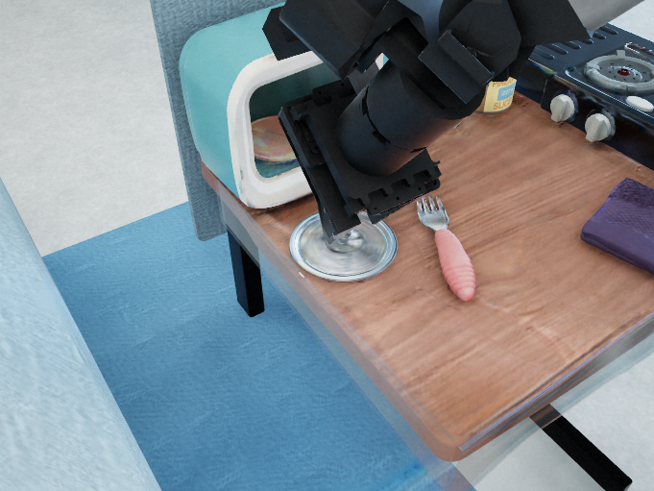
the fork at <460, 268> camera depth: 53.9 centimetres
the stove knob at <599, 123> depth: 68.2 centimetres
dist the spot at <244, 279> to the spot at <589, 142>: 41.4 centimetres
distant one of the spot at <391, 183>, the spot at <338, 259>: The spot at <338, 259>
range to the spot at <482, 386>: 47.1 centimetres
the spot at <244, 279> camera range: 76.4 centimetres
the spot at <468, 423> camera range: 44.9 centimetres
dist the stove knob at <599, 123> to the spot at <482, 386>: 35.7 centimetres
